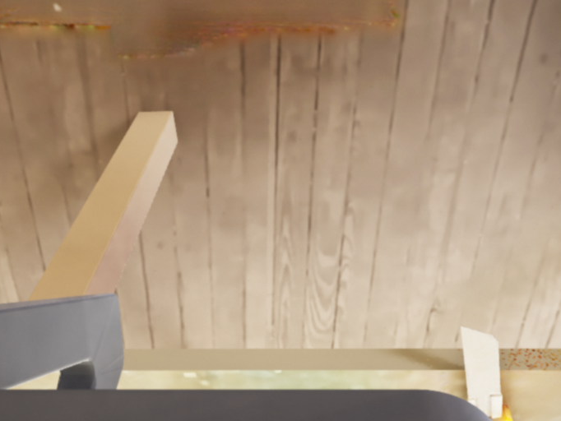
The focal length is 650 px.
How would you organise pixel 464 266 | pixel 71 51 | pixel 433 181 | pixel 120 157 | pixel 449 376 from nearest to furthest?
pixel 449 376
pixel 120 157
pixel 71 51
pixel 433 181
pixel 464 266

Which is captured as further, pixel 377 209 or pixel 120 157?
pixel 377 209

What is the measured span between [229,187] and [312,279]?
26.4 cm

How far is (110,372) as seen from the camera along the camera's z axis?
0.377 feet

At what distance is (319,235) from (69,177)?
47.6 cm

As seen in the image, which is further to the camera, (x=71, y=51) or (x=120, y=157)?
(x=71, y=51)

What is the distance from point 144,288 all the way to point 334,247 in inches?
15.79

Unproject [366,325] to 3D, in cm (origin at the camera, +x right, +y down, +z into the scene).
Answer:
(18.3, 24.4, 137.2)

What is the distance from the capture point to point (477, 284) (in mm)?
1297

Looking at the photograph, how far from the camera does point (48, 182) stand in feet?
4.02

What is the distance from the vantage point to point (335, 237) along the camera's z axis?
49.39 inches

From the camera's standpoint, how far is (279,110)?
1.12 metres

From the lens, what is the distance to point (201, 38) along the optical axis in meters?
1.06

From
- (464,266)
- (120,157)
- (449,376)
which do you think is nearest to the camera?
(449,376)

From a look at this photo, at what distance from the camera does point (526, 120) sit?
1.10 metres

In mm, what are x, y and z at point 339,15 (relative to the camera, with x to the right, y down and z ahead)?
(94, -310, 1025)

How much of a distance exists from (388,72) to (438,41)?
9.3 cm

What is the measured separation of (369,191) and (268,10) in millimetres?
375

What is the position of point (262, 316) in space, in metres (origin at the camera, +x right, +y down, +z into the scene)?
(-0.036, 0.225, 1.374)

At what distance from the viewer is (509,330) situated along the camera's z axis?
1359mm

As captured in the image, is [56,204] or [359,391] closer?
[359,391]

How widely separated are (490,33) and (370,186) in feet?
1.11

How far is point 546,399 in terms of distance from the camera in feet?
1.28
